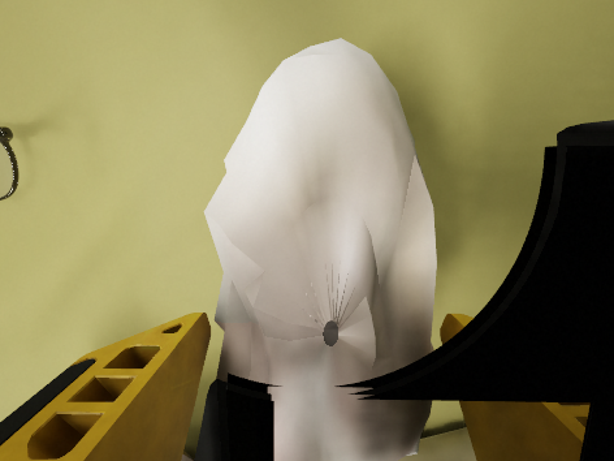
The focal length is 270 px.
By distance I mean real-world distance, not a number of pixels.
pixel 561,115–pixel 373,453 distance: 24.2 centimeters
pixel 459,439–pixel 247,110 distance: 33.7 centimeters
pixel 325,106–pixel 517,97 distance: 17.3 centimeters
